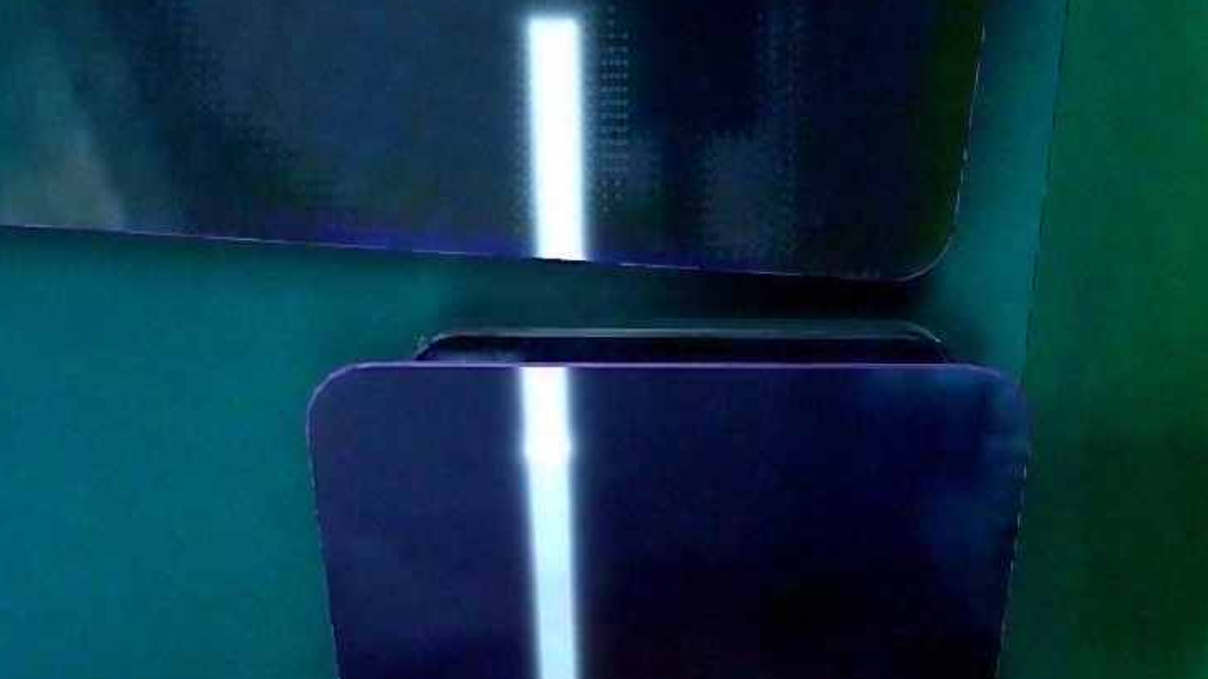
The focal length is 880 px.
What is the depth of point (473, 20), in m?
0.106
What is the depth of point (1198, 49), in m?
0.117
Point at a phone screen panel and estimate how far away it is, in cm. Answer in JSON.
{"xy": [596, 659], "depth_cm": 10.1}
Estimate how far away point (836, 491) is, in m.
0.095
